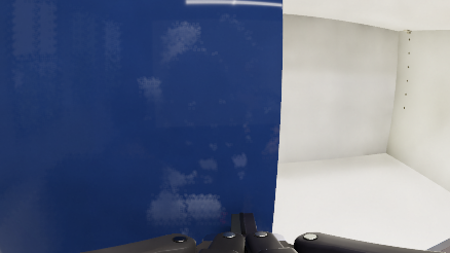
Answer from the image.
Q: How do I get my jaws over to the spot at (410, 236)? Need all three directions. Use cm. Answer in a sentence.
A: For the jaws to reach the spot at (410, 236), they need to travel 24.2 cm right, 8.6 cm down and 14.6 cm forward.
Q: What move in the gripper's own frame would carry the fingertips to the spot at (209, 220) in cm? Answer in a sentence.
A: Seen from the gripper's frame, the fingertips reach the spot at (209, 220) by moving 2.0 cm left, 0.2 cm up and 1.1 cm forward.
Q: How far to go forward till I'm level with the spot at (315, 183) in cm? Answer in a sentence.
A: The remaining forward travel before the fingers are even with the spot at (315, 183) is 31.4 cm.
Q: teleop check: sideways distance from claw to the spot at (315, 183) in cm? Answer in a sentence.
A: The side-to-side move that centers the gripper on the spot at (315, 183) is 14.5 cm right.
